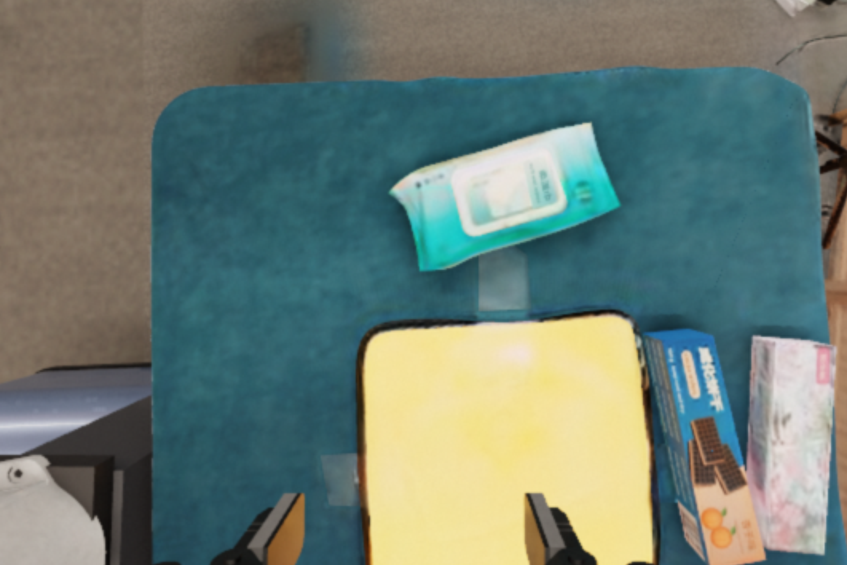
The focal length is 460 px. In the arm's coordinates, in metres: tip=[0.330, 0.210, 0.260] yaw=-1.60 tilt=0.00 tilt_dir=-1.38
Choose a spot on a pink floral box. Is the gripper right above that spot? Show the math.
Pink floral box: at (787, 466)
Where the gripper would land: (432, 357)
Gap right in the picture ≈ 0.339 m
Gap up in the picture ≈ -0.095 m
Picture right, in the arm's axes = (cos(yaw), sin(yaw)) = (cos(-1.60), sin(-1.60)) = (-0.029, -1.000)
Picture up, in the arm's axes = (-sin(yaw), cos(yaw)) = (1.000, -0.029)
Move = gap right · picture right + gap up · picture up = 0.339 · (-0.029, -1.000) + (-0.095) · (1.000, -0.029) = (-0.105, -0.336) m
Goal = tip + move = (0.330, 0.210) + (-0.105, -0.336) = (0.225, -0.126) m
Distance to move = √((-0.105)² + (-0.336)²) = 0.352 m
Lined up (within 0.02 m)? 0.352 ≥ 0.02, so no
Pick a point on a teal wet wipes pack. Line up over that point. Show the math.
Teal wet wipes pack: at (520, 193)
Where the gripper would land: (432, 357)
Gap right in the picture ≈ 0.084 m
Gap up in the picture ≈ 0.164 m
Picture right, in the arm's axes = (cos(yaw), sin(yaw)) = (cos(-1.60), sin(-1.60)) = (-0.029, -1.000)
Picture up, in the arm's axes = (-sin(yaw), cos(yaw)) = (1.000, -0.029)
Move = gap right · picture right + gap up · picture up = 0.084 · (-0.029, -1.000) + 0.164 · (1.000, -0.029) = (0.162, -0.089) m
Goal = tip + move = (0.330, 0.210) + (0.162, -0.089) = (0.492, 0.121) m
Distance to move = √(0.162² + (-0.089)²) = 0.185 m
Lined up before moving (within 0.02 m)? 0.185 ≥ 0.02, so no
